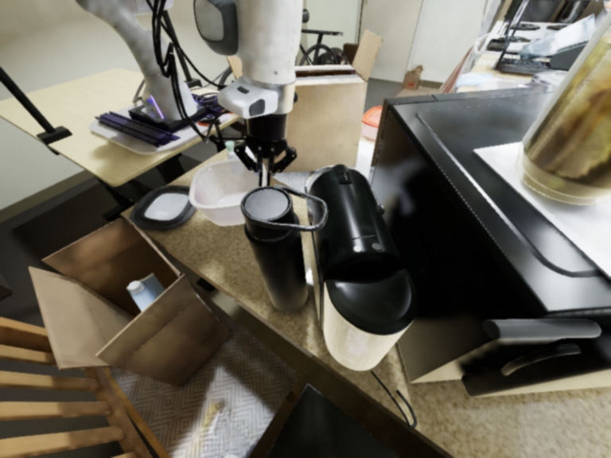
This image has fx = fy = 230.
1. Tell which is farther away: the black coffee machine at [341, 248] or the surface at [246, 360].
Measured from the camera, the farther of the black coffee machine at [341, 248] and the surface at [246, 360] is the surface at [246, 360].
2. The chair at [95, 381] is how far from the camera?
The z-distance from the camera to the chair at [95, 381] is 527 mm.
3. Tell me: the surface at [267, 245] or the open box at [108, 324], which is nearer the camera?
Of the surface at [267, 245] and the open box at [108, 324], the camera is closer to the surface at [267, 245].
4. Depth-wise, the surface at [109, 106] or the surface at [97, 340]: which comes first?
Of the surface at [109, 106] and the surface at [97, 340], the shallower in depth is the surface at [97, 340].
